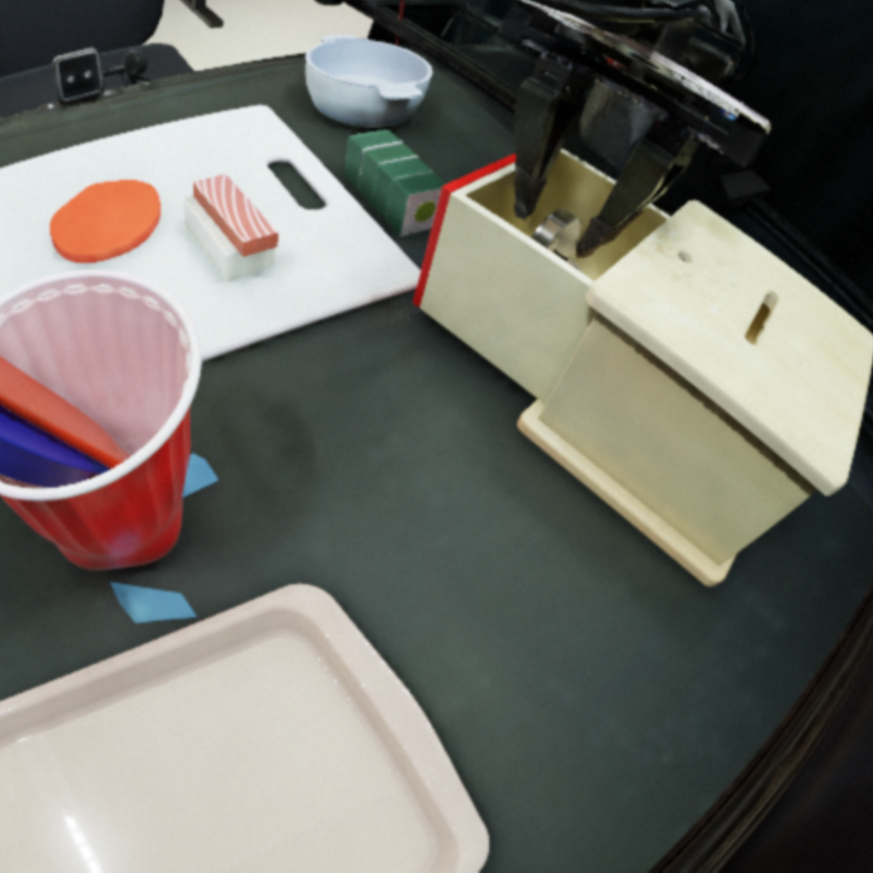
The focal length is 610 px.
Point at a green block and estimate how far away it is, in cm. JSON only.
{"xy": [358, 146], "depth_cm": 44.1}
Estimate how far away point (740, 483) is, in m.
0.262
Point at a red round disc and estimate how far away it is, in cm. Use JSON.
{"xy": [123, 220], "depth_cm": 37.3}
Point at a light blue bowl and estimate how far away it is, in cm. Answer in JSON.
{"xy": [384, 95], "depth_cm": 48.1}
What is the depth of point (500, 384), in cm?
36.5
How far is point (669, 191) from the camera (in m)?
0.518
